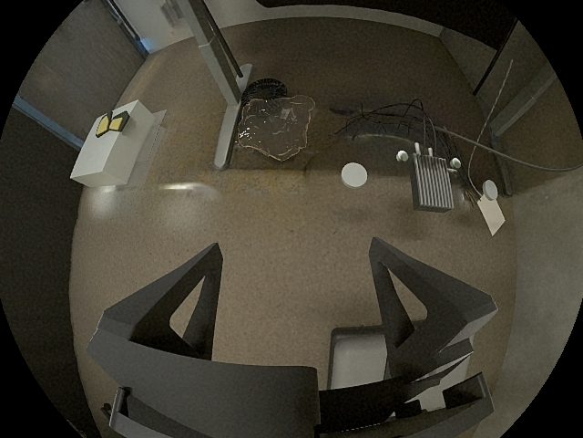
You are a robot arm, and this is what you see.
Looking at the fingertips, which is closer: pixel (352, 181) or pixel (421, 158)? Reply in plain English.
Out of pixel (352, 181) and pixel (421, 158), the TCP is closer to pixel (352, 181).
